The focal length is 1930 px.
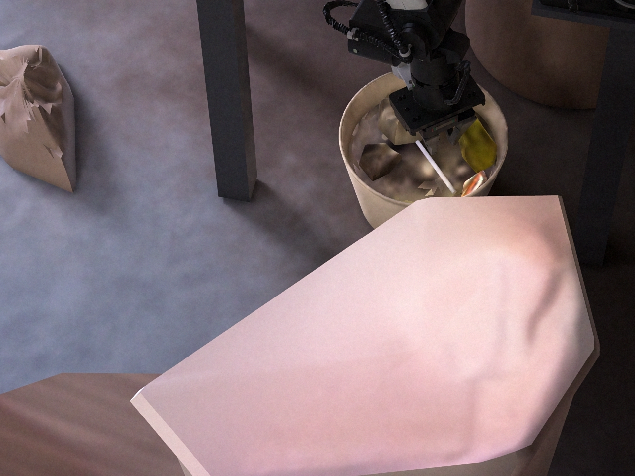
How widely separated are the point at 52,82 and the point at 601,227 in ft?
2.462

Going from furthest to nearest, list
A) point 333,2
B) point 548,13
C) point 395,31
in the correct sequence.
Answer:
point 333,2 → point 395,31 → point 548,13

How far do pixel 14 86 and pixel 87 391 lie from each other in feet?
1.905

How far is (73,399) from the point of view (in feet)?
6.900

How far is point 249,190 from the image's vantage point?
250.3 centimetres

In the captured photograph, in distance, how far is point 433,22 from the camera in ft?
7.146

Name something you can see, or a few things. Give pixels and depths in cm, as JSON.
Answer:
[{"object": "dark food scrap", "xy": [377, 160], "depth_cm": 242.0}]

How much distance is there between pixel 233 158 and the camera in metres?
2.442

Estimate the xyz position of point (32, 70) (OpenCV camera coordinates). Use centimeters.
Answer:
(-37.4, -22.1, 253.9)

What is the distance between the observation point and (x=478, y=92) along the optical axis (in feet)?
7.681

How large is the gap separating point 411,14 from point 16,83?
24.05 inches

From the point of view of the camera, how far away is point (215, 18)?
2.197m

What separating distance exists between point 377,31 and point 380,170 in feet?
0.720

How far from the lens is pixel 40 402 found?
6.896 ft

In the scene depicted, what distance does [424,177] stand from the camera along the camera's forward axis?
242.6cm

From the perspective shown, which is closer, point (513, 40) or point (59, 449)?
point (59, 449)

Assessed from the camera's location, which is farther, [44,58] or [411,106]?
[44,58]

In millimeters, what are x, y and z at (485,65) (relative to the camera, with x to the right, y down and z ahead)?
(228, -234, 2622)
